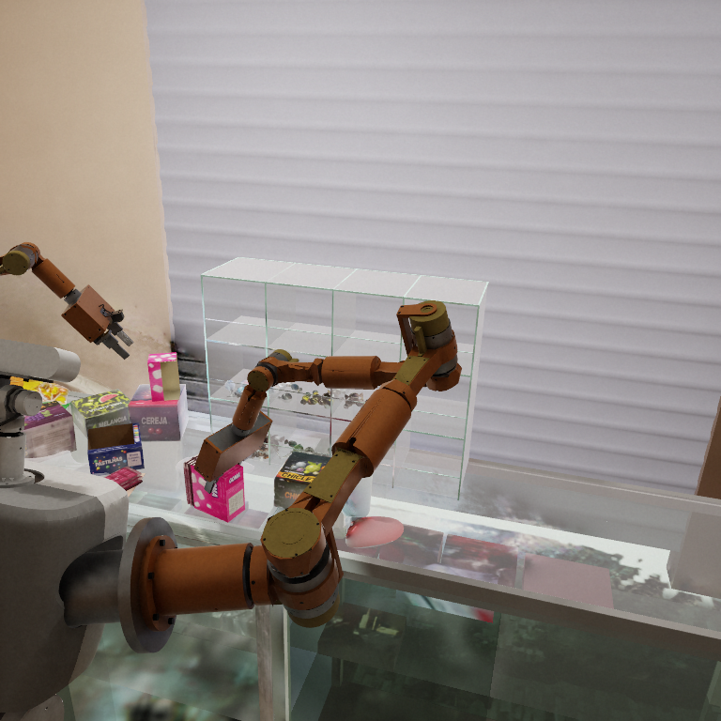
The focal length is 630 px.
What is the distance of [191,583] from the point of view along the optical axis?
0.779 metres

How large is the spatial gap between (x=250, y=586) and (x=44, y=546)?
24.9cm

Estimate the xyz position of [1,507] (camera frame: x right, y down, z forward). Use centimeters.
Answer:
(-43.4, 17.8, 76.3)

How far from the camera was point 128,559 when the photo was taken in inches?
29.81

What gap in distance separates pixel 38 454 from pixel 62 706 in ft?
2.318

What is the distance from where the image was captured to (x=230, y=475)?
4.161ft

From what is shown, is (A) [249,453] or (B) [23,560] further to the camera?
(A) [249,453]

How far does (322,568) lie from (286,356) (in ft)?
1.700

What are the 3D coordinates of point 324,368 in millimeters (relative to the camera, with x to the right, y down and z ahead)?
(-63, 14, 1107)

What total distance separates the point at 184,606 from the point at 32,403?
0.333 metres

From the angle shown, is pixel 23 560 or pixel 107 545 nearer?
pixel 23 560

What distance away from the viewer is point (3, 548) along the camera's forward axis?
0.759 metres

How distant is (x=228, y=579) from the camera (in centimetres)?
77.6

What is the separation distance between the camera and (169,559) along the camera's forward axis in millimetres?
800

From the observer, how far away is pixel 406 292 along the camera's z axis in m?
1.290

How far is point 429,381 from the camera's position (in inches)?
40.79

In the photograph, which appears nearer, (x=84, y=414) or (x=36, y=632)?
(x=36, y=632)
